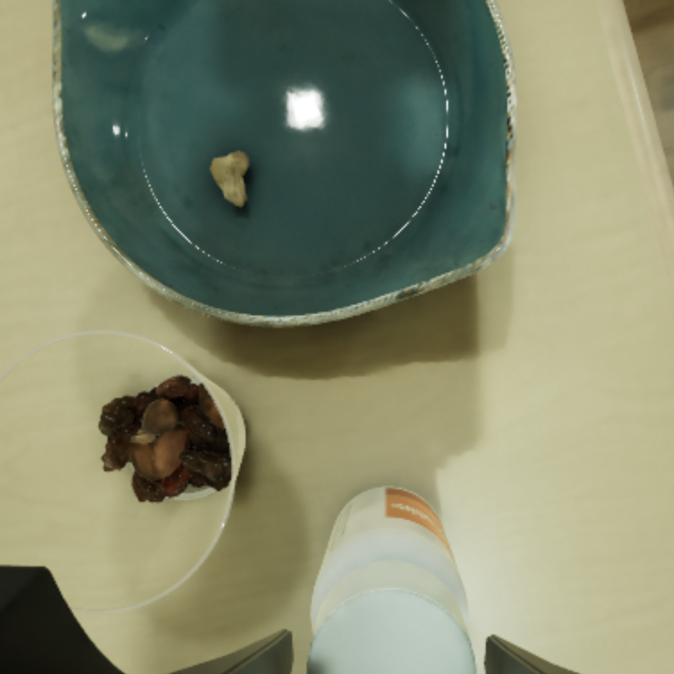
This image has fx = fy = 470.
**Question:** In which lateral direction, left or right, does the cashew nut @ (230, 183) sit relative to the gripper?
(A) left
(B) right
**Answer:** A

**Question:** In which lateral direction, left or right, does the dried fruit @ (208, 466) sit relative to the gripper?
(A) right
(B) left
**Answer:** B

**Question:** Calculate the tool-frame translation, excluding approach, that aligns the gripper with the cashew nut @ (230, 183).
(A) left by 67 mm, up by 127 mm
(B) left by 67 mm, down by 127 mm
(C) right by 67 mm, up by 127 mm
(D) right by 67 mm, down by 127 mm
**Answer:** A

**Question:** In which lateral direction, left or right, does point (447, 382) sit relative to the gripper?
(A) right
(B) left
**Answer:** A

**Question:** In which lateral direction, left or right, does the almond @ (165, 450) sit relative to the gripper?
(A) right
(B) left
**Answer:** B

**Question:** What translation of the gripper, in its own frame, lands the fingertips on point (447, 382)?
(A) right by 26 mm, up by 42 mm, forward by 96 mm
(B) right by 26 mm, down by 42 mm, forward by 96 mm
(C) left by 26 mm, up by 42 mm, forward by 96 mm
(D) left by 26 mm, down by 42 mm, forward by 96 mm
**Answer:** A

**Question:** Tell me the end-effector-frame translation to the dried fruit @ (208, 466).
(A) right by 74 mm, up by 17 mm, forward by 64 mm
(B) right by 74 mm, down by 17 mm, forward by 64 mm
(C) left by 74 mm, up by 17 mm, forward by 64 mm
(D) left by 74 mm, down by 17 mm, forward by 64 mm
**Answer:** C

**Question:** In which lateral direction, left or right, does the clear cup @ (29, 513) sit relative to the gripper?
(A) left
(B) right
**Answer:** A

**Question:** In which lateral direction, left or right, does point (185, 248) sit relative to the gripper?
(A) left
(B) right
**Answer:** A

